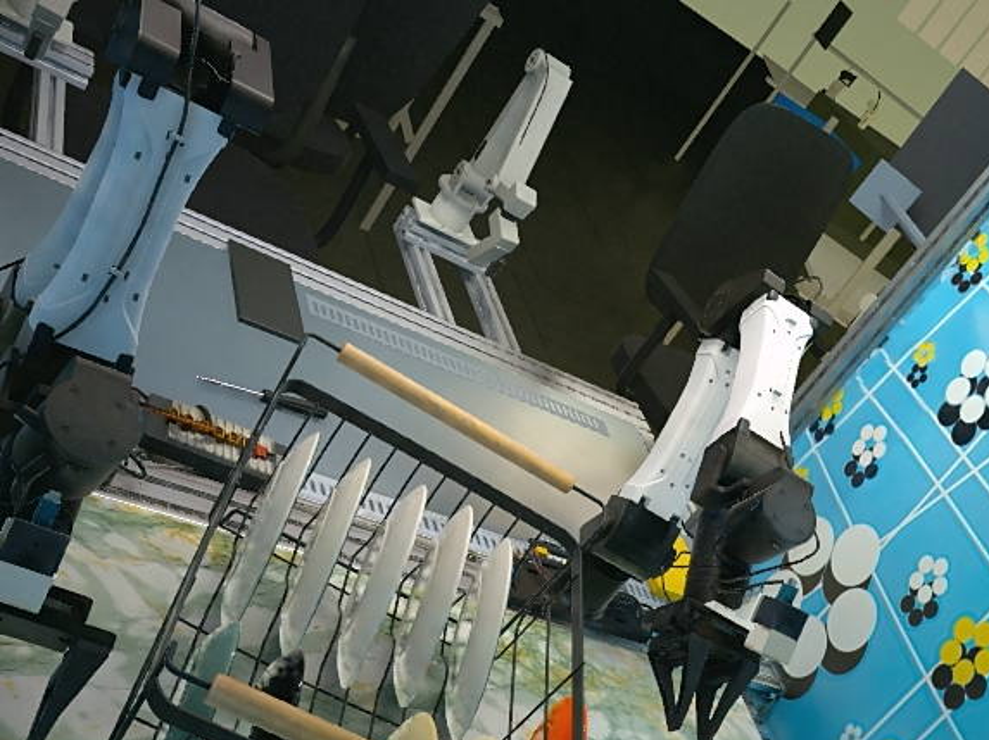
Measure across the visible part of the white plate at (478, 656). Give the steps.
True size ~ 16.7 cm
Edge pixels: (451, 736), (500, 543)
Size in pixels = sqrt((500 - 451)**2 + (736 - 543)**2) = 199 px
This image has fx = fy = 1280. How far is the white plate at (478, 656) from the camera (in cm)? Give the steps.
Depth = focal length * true size / size in pixels = 1280 * 16.7 / 199 = 107.4 cm
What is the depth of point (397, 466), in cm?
141.3
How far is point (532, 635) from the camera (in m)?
1.329
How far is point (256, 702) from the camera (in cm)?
72.5
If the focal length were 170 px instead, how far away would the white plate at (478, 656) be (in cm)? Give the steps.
Depth = focal length * true size / size in pixels = 170 * 16.7 / 199 = 14.3 cm
